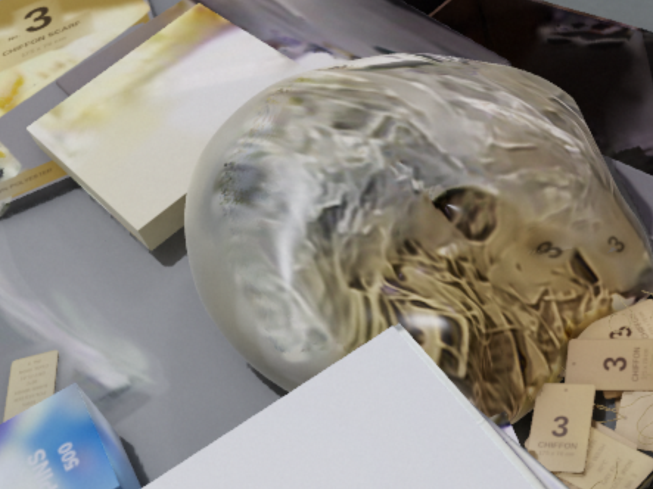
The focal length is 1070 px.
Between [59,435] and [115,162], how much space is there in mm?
308

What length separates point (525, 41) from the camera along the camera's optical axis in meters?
1.369

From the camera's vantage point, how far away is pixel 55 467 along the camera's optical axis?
2.384ft

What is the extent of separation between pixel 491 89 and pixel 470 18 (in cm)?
64.1

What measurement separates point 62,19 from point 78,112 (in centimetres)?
22.1

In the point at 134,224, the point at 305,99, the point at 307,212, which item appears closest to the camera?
the point at 307,212

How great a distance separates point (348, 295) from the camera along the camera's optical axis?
0.707m

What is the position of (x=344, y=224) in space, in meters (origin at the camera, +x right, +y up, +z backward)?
(0.012, 0.013, -0.728)

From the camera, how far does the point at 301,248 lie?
72.2cm

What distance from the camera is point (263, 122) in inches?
31.46

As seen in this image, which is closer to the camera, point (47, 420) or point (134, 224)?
point (47, 420)

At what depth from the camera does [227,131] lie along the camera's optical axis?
827mm

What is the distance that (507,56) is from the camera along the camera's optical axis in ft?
4.645

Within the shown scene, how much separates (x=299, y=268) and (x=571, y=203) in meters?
0.193

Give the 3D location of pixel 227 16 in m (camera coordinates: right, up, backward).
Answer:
(-0.100, 0.232, -1.128)

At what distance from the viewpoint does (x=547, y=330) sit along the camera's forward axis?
2.401 feet

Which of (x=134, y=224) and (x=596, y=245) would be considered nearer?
(x=596, y=245)

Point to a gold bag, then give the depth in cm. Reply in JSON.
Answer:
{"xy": [25, 43], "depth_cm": 120.8}
